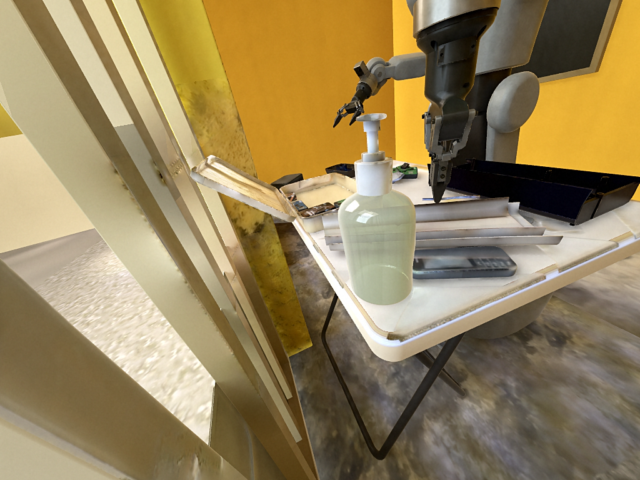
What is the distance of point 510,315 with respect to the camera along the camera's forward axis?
0.80 m

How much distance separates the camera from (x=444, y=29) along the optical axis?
202 mm

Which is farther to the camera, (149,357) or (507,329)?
(149,357)

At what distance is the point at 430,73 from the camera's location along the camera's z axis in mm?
234

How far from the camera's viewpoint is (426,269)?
271 mm

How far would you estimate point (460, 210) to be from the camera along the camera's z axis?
0.34m

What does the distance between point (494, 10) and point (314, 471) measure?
1.04m

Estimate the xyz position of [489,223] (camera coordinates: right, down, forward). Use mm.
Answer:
(250, -24, 317)

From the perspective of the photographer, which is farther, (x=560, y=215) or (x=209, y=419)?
(x=209, y=419)

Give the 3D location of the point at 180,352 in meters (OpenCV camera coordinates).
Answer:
(-0.938, 0.753, 1.441)

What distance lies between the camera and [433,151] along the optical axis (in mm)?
261

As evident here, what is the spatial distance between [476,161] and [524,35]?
35.1 centimetres

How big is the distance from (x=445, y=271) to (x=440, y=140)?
0.16m

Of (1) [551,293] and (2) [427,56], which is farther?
(1) [551,293]

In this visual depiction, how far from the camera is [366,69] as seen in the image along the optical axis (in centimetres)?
86.7

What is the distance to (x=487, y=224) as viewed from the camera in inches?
12.42

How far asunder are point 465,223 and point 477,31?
22.6 cm
